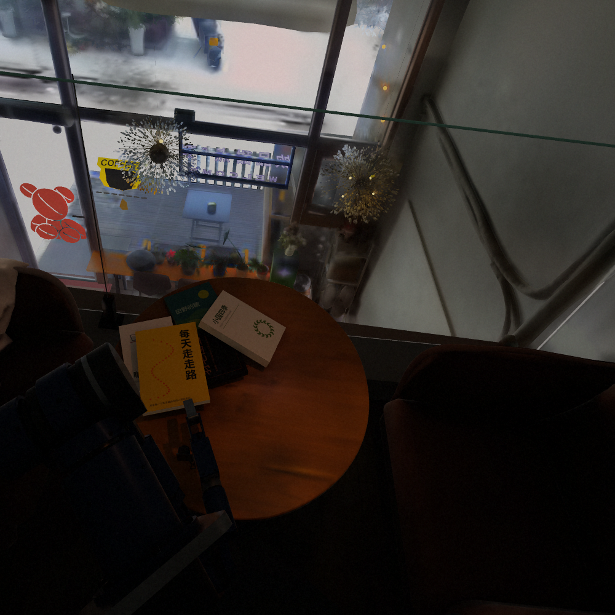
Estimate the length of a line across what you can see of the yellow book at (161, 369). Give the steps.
True span: about 16.3 cm
Opposite edges: (139, 374), (202, 362)
Apparent span = sqrt((202 - 139)^2 + (374 - 362)^2) = 64 px
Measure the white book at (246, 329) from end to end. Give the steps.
True span: about 21.6 cm
Opposite edges: (210, 308), (276, 348)
Apparent span = sqrt((276 - 210)^2 + (348 - 308)^2) = 77 px
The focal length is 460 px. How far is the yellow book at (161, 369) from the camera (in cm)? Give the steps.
Distance from the camera = focal length * true span / apparent span = 460 * 16.3 / 64 = 117.2 cm
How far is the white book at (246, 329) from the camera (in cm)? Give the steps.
Distance from the camera = focal length * true span / apparent span = 460 * 21.6 / 77 = 129.0 cm
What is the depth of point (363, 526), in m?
1.683
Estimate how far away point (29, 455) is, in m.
0.522
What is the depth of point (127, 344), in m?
1.257
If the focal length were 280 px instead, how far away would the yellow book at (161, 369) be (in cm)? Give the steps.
Distance from the camera = focal length * true span / apparent span = 280 * 16.3 / 64 = 71.3 cm
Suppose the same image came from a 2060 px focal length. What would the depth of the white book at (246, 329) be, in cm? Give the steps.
Distance from the camera = focal length * true span / apparent span = 2060 * 21.6 / 77 = 577.9 cm
